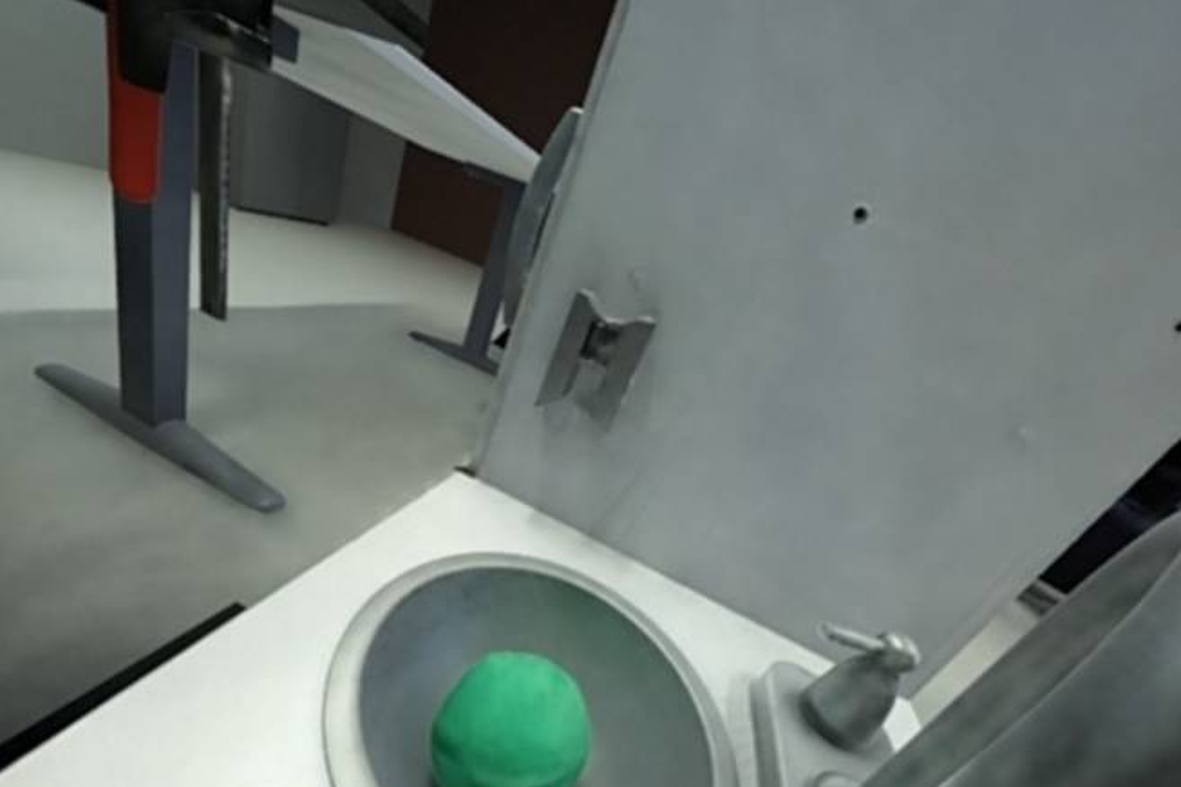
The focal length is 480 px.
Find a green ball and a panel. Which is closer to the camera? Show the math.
Green ball: at (480, 744), depth ≈ 17.6 cm
Panel: at (521, 284), depth ≈ 30.2 cm
Compare the depths: 17.6 < 30.2
Answer: green ball
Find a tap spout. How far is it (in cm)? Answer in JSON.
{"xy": [1105, 764], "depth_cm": 6.5}
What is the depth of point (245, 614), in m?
0.178
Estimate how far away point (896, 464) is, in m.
0.237
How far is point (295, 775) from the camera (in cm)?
13.9
